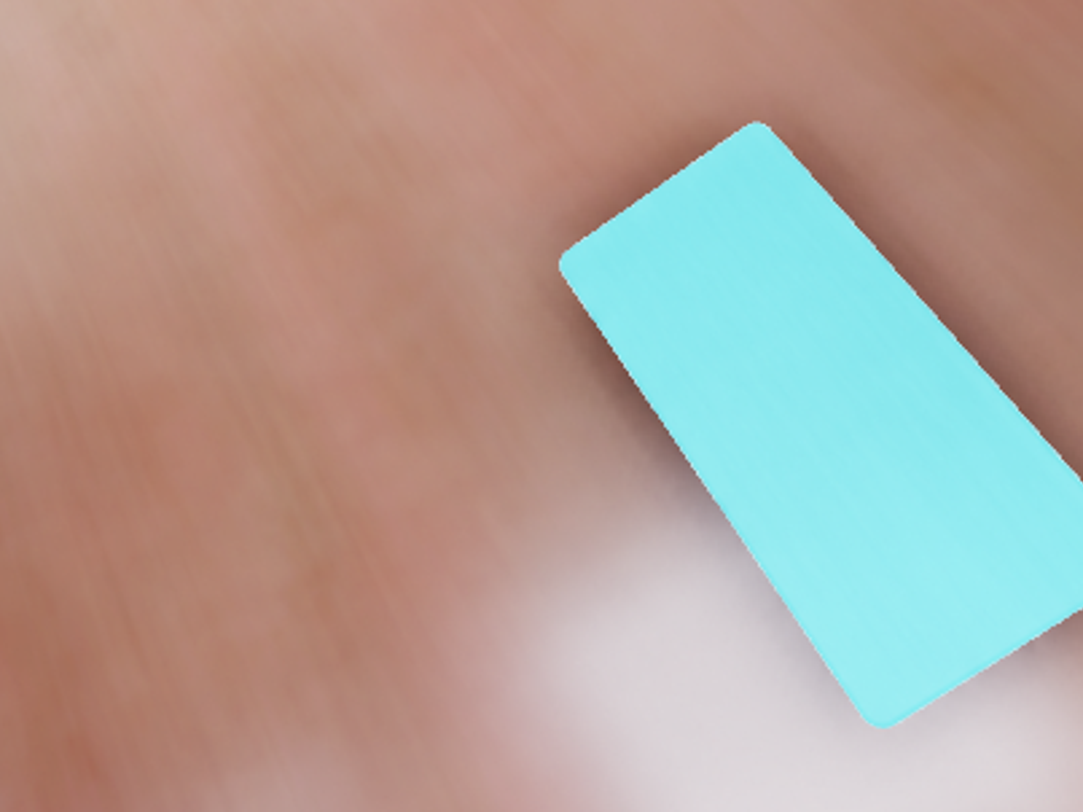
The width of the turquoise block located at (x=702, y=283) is one inch.
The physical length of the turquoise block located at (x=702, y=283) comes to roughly two inches.
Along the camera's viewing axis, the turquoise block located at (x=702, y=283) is three inches out.
